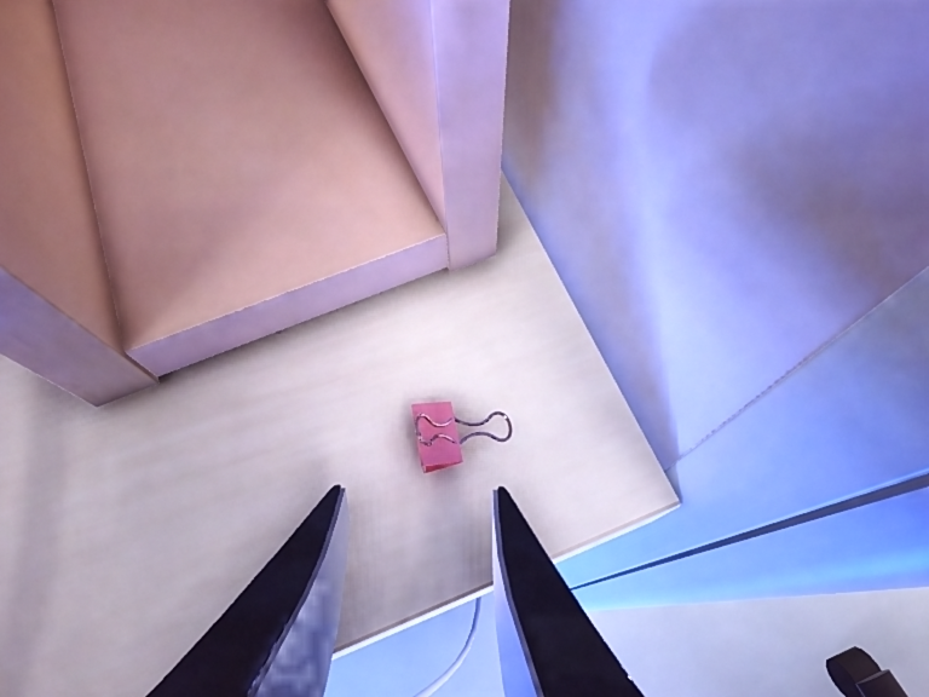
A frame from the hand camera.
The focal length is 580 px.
Laterally, the spot at <218, 373> lies away from the gripper tips by 5.5 cm to the left.
Laterally, the spot at <123, 283> lies away from the gripper tips by 7.3 cm to the left.
Laterally, the spot at <113, 79> lies away from the gripper tips by 9.4 cm to the left.
